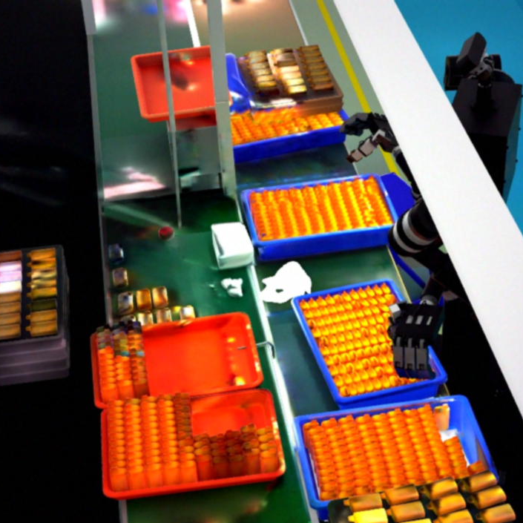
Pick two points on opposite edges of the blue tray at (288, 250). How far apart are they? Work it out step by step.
Physical span ~ 47.2 cm
Edges: (247, 225), (393, 206)
Span in the image = sqrt((393 - 247)**2 + (225 - 206)**2) = 147 px
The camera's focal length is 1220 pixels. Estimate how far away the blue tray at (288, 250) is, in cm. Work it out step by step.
Distance = focal length * physical span / span in the image = 1220 * 47.2 / 147 = 391.7 cm
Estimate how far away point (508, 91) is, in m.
3.330
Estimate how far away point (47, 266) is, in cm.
359.6
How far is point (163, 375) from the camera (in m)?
3.338
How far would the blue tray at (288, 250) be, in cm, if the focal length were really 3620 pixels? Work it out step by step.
Distance = focal length * physical span / span in the image = 3620 * 47.2 / 147 = 1162.3 cm
